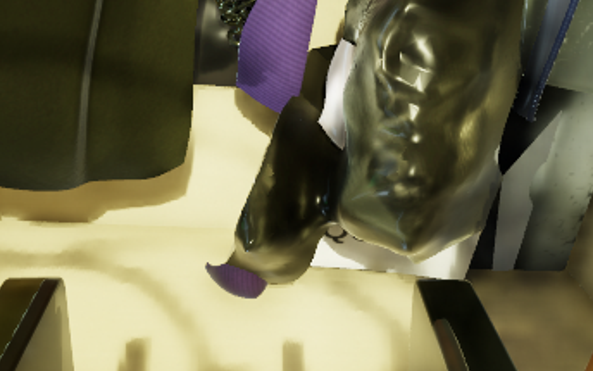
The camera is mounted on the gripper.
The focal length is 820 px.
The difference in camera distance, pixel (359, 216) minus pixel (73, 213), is -7.4 centimeters.
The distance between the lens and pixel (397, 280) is 35.1 centimeters.
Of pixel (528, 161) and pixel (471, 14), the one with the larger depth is pixel (528, 161).
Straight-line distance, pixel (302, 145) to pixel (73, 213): 11.2 centimeters.
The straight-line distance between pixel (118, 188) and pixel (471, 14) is 16.3 centimeters.
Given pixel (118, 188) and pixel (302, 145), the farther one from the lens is pixel (118, 188).
